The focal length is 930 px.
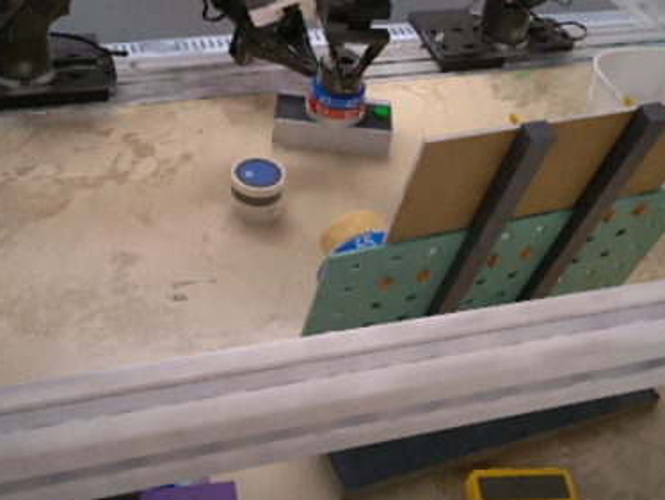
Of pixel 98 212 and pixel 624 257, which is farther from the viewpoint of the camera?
pixel 98 212

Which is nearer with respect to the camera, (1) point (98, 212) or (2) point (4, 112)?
(1) point (98, 212)

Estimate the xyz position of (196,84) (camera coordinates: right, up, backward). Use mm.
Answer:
(-163, 199, -1110)

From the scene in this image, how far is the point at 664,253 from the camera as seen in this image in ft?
3.211

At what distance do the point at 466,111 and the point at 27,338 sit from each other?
23.38 inches

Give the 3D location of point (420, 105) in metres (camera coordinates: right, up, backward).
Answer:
(0.107, 0.176, -1.127)

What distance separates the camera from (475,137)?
562mm

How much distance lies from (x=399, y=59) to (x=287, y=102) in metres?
0.232

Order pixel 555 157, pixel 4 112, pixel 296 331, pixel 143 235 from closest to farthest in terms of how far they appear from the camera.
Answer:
pixel 555 157 → pixel 296 331 → pixel 143 235 → pixel 4 112

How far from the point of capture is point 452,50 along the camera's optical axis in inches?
46.68

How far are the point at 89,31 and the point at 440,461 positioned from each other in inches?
28.63

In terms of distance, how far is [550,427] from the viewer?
0.771 metres

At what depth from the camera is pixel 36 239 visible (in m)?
0.882

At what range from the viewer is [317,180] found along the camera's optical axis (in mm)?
997

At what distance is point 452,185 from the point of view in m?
0.599

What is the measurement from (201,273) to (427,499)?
0.981 ft

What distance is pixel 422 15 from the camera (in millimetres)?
1266
